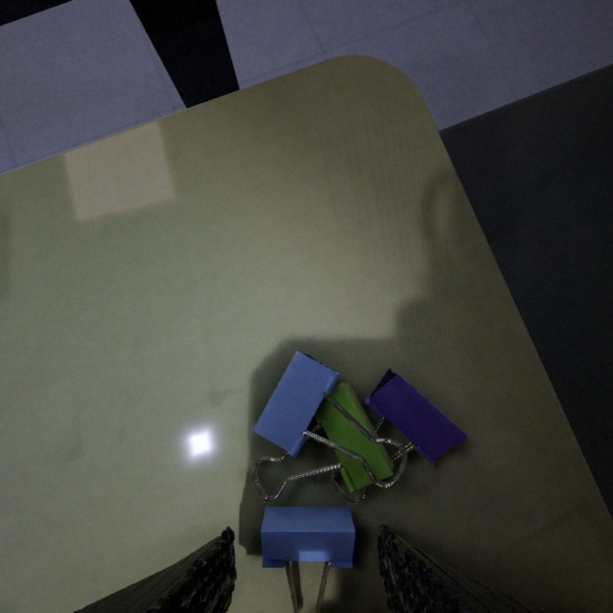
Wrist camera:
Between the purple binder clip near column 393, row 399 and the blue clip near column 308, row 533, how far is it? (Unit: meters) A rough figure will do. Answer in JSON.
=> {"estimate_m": 0.05}
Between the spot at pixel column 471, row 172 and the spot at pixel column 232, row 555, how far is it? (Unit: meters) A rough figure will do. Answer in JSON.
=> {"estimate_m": 0.53}
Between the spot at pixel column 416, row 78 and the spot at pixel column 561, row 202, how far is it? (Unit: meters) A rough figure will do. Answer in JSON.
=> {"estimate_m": 0.75}
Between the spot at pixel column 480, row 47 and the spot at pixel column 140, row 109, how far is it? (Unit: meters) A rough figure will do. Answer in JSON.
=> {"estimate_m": 1.10}
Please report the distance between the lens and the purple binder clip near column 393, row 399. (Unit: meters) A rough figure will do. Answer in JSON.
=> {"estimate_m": 0.11}
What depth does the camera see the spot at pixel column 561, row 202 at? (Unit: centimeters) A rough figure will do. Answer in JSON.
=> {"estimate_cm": 44}
